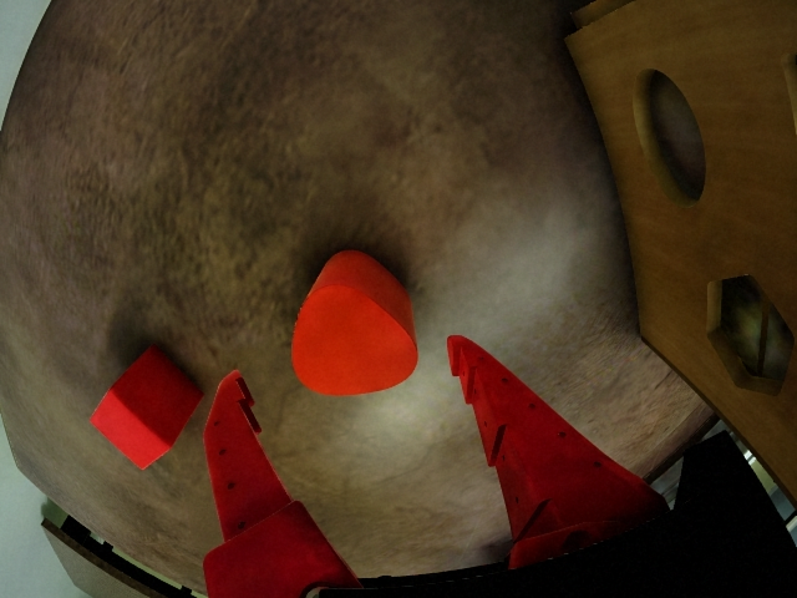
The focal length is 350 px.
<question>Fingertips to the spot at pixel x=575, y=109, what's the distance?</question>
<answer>106 mm</answer>
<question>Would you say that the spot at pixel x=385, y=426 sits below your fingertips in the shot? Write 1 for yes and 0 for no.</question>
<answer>1</answer>
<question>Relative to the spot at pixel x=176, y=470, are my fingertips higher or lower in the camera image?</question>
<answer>higher</answer>
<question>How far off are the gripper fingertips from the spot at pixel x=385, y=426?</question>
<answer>68 mm</answer>
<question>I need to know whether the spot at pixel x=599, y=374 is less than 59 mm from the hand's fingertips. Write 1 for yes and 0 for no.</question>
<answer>0</answer>
